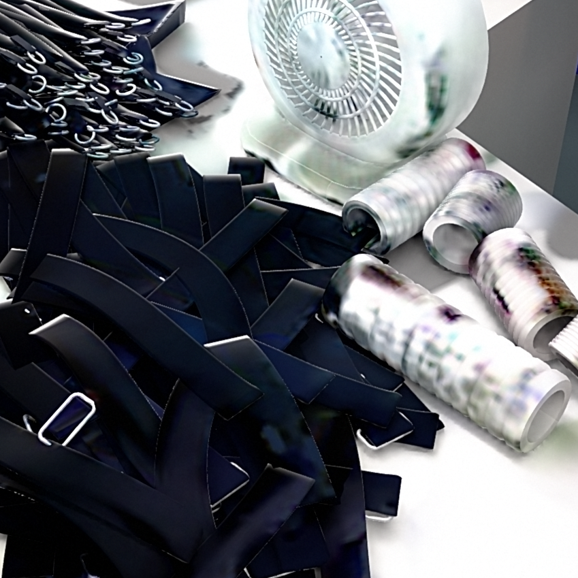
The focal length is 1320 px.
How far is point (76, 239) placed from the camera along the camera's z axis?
1.235m

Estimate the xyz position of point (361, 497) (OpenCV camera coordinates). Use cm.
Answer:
(5.5, 15.7, 99.6)

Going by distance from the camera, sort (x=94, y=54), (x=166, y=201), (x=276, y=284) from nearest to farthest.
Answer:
(x=276, y=284) → (x=166, y=201) → (x=94, y=54)

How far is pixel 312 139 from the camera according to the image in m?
1.372

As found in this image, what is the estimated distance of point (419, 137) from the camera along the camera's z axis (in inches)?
50.51

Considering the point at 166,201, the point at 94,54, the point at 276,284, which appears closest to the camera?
the point at 276,284

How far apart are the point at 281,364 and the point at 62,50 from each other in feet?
1.832

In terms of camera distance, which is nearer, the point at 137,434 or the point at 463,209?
the point at 137,434

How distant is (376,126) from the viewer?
52.44 inches

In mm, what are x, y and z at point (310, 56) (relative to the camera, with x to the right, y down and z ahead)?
(21, -230, 1301)

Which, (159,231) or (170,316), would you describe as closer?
(170,316)

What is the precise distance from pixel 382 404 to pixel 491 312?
0.185m

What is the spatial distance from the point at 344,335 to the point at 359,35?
0.296 m

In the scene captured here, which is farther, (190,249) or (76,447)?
(190,249)

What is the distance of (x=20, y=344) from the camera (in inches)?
43.85

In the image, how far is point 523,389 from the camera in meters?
1.044

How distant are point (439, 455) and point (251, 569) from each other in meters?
0.203

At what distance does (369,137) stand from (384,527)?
443 mm

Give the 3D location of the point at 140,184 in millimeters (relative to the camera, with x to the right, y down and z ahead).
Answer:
(-150, -105, 1324)

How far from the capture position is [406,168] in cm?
127.5

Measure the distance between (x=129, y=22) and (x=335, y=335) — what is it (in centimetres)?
53.1

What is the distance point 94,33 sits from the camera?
4.856 feet

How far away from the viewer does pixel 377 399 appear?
1091 millimetres
